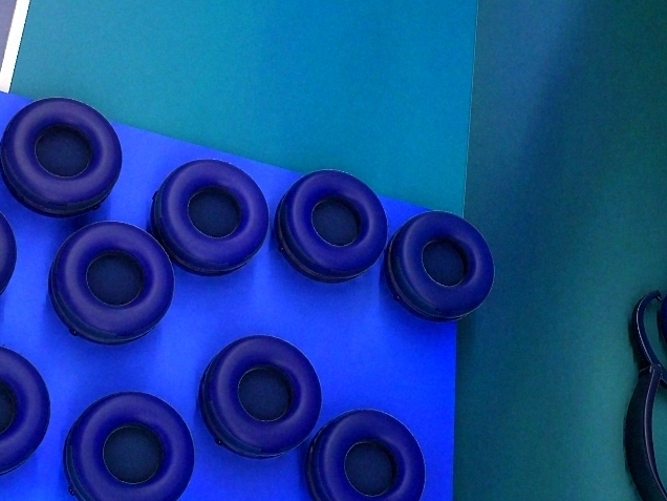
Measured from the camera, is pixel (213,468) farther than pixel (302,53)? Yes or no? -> no
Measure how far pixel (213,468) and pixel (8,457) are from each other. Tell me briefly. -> Straight line: 14.7 cm.
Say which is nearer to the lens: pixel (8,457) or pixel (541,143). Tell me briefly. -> Should be pixel (8,457).
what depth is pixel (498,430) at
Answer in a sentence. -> Its depth is about 95.5 cm.
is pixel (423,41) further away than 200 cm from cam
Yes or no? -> no
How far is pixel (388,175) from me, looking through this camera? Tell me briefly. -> 99.0 cm from the camera.
